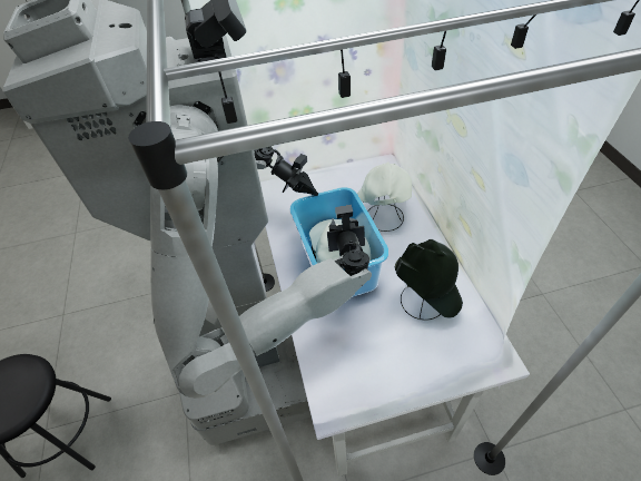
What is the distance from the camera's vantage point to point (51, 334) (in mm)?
2218

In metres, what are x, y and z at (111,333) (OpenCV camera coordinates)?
(-1.049, 0.468, 2.201)

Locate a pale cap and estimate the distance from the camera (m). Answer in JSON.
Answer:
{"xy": [378, 179], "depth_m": 1.395}

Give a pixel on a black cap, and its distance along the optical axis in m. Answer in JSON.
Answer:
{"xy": [430, 271], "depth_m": 1.170}

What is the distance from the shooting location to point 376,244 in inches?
52.01

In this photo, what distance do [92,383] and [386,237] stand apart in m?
1.539

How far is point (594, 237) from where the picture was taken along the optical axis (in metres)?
2.408

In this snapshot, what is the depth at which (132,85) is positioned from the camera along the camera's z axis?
77.7 cm

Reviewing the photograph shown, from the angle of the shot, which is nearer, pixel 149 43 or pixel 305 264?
pixel 149 43

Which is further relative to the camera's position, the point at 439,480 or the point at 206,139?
the point at 439,480

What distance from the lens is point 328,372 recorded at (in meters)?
1.223

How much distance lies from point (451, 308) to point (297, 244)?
57.2 centimetres

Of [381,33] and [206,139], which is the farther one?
[381,33]

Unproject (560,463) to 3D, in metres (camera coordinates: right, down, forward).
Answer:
(0.939, 0.874, 1.695)

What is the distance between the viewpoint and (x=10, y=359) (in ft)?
5.336

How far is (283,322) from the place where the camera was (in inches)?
38.36

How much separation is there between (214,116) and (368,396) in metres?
0.808

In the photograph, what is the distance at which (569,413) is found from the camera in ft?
5.950

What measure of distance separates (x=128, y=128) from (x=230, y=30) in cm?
27.5
